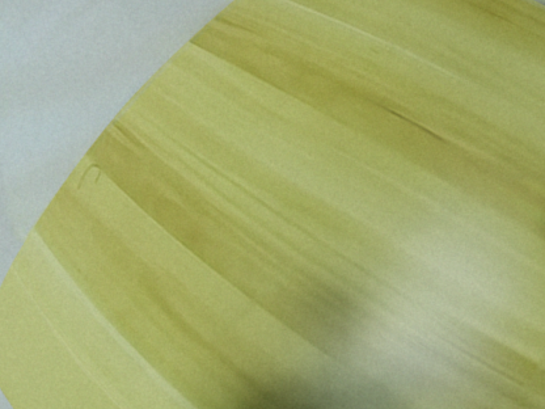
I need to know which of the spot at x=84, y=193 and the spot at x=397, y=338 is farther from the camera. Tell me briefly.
The spot at x=84, y=193, by depth.

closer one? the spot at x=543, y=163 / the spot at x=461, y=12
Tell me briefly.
It looks like the spot at x=543, y=163 is nearer.

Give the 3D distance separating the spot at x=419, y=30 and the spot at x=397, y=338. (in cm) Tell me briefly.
25.3 centimeters

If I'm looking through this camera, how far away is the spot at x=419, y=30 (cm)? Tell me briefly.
That's 30.3 centimeters.

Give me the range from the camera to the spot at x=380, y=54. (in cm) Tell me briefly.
Roughly 30.1 centimeters from the viewpoint.

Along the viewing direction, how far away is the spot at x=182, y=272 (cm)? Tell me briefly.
26.8 centimeters.

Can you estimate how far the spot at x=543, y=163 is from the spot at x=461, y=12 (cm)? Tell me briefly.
Around 16.5 centimeters, point to point.

